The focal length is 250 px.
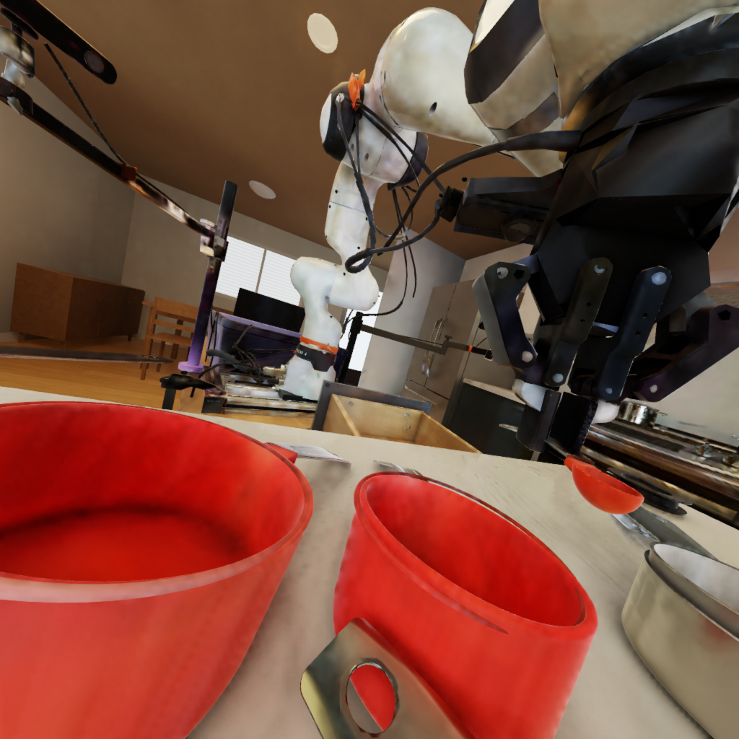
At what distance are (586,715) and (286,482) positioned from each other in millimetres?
107

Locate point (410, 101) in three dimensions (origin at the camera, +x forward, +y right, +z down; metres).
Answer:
(0.327, 0.054, -0.354)

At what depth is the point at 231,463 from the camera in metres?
0.09

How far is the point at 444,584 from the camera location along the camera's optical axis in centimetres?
4.7

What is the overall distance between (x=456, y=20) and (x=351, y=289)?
451 millimetres

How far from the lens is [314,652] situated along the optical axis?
2.60 inches

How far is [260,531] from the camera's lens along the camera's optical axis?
83mm

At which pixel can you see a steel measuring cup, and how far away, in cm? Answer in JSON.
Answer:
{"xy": [678, 566], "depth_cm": 10.4}

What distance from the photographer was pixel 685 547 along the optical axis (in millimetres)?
108

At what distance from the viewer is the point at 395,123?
1.284 ft

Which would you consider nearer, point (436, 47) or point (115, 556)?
point (115, 556)

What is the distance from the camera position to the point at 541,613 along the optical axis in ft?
0.23

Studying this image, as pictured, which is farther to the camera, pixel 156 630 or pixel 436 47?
pixel 436 47

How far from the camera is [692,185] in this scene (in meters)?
0.10

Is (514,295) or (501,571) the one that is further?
(514,295)

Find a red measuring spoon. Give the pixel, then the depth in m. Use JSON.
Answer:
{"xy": [616, 498], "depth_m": 0.092}

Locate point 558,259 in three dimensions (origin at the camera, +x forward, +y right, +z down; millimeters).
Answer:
(130, 99, -58)

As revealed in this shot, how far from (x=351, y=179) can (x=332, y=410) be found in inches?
20.39

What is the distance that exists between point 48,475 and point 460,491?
0.425 ft
